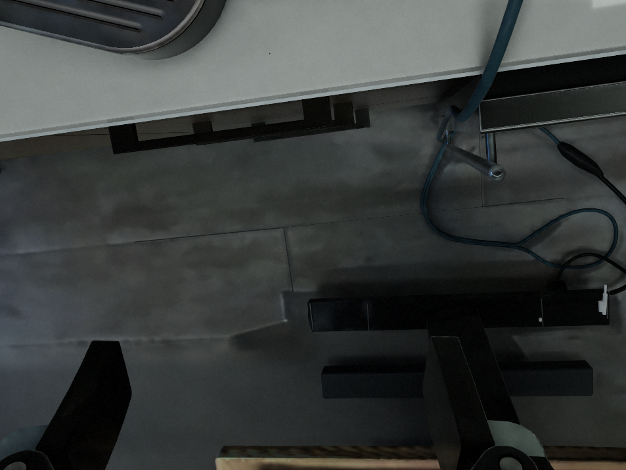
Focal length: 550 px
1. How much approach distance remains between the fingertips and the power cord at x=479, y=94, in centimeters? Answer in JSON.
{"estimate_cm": 24.6}
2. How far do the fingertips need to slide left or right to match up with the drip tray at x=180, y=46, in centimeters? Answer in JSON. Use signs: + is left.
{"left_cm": 8.1}
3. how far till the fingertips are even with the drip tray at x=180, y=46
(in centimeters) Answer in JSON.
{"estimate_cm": 25.8}
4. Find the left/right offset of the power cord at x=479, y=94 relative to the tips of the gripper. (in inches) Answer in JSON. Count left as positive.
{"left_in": -4.8}
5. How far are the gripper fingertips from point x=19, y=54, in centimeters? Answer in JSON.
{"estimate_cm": 36.4}
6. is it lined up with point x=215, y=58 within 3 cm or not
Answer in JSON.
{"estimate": false}
